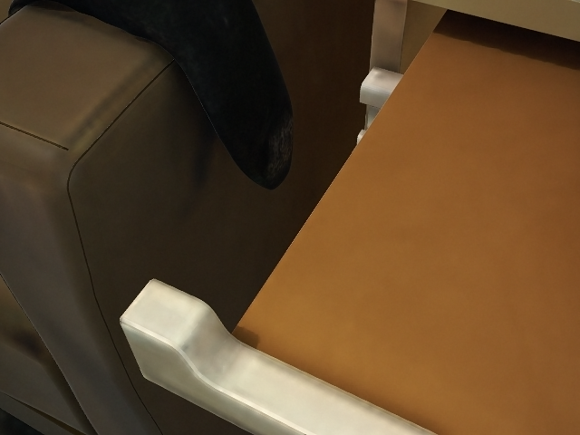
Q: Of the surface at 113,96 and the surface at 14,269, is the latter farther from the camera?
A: yes
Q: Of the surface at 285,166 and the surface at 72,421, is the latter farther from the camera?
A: yes
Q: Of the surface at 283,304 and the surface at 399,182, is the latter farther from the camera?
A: yes
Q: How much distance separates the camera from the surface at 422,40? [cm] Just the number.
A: 38.4
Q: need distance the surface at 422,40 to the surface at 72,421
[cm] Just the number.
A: 49.3
